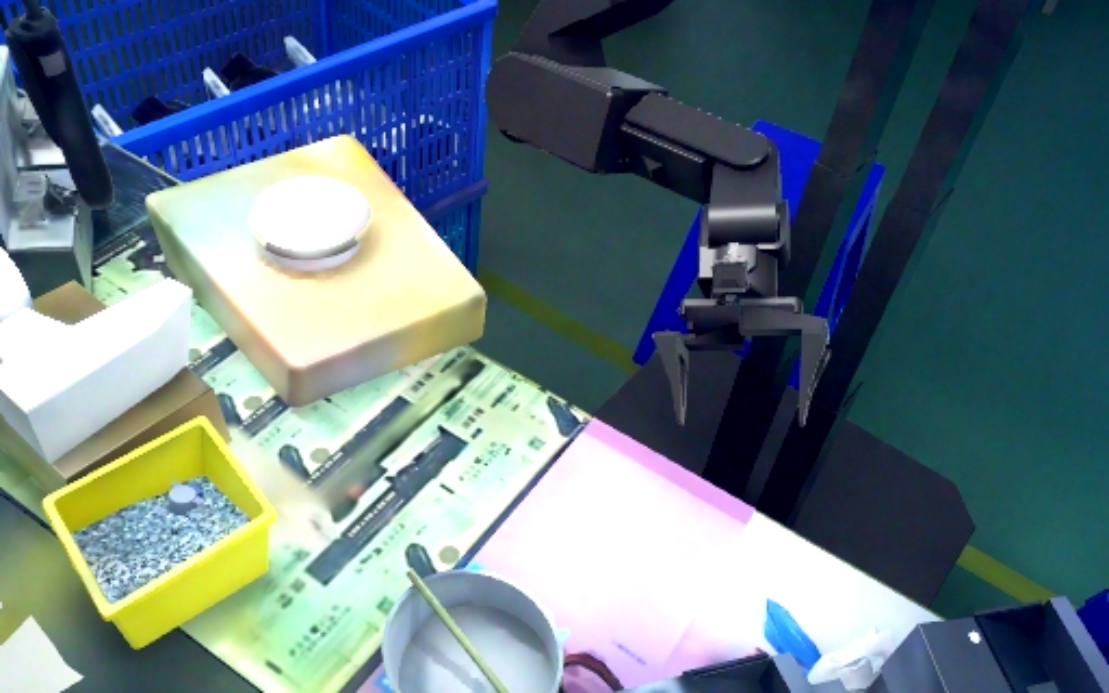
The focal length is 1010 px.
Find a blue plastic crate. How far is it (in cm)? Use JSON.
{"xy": [393, 37], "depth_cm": 152.3}
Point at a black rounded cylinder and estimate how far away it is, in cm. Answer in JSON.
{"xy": [46, 68], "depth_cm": 91.4}
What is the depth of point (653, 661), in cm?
83.3
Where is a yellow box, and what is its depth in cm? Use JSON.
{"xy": [185, 442], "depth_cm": 85.2}
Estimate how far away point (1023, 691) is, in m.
0.694
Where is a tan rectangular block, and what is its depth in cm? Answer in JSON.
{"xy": [293, 343], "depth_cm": 92.7}
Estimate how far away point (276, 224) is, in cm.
97.5
